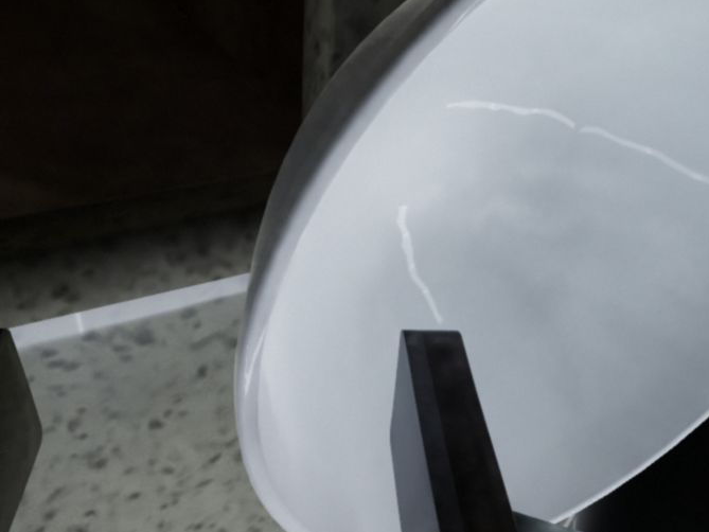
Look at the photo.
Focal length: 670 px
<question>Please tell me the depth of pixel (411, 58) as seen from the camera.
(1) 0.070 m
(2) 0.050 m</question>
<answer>1</answer>
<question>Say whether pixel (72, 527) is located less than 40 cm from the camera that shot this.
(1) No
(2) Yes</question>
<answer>2</answer>
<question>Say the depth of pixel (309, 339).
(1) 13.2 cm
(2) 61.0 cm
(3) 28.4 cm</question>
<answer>1</answer>
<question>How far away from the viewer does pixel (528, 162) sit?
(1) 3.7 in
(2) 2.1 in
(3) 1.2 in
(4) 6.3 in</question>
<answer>4</answer>
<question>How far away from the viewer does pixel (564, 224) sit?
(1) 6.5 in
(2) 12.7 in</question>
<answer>1</answer>
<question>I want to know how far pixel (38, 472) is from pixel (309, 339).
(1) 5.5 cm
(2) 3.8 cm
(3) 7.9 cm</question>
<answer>3</answer>
